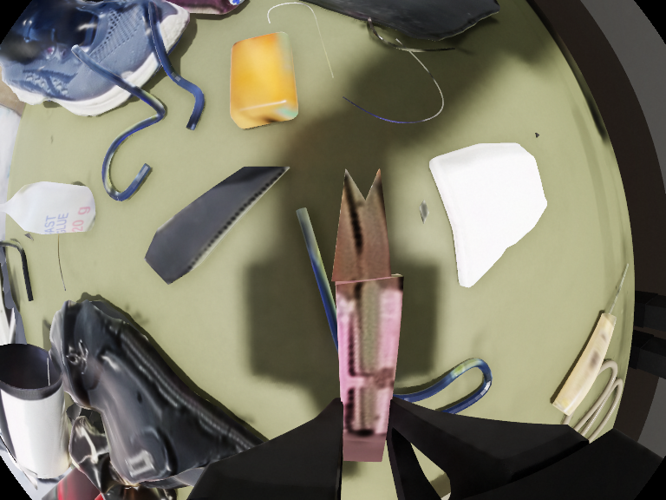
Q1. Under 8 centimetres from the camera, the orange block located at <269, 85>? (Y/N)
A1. N

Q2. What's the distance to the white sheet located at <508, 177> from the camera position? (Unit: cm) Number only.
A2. 14.3

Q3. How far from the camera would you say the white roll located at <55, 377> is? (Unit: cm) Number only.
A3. 12.9

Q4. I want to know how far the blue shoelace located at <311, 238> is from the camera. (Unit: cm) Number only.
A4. 14.8

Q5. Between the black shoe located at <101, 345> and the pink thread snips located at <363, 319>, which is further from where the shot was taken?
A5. black shoe

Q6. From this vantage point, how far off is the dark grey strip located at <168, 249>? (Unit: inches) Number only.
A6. 5.9

